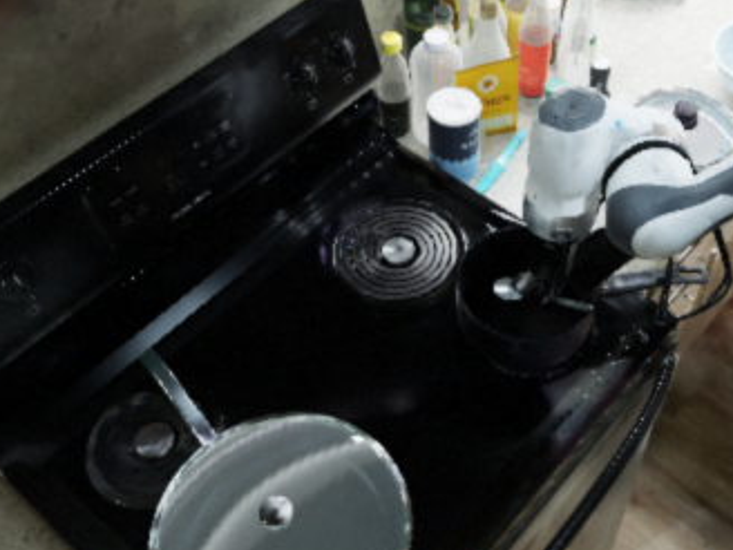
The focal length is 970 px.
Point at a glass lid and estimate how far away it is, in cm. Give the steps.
Position in the image: (269, 504)
Endpoints: (150, 538), (410, 538)
Size in the image = 410 - 150 = 260 px
Physical size ≈ 29.6 cm
Depth = focal length × physical size / size in the image = 970 × 29.6 / 260 = 110.4 cm
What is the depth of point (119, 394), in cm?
130.6
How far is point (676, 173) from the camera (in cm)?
100.6
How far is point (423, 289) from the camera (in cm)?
140.6
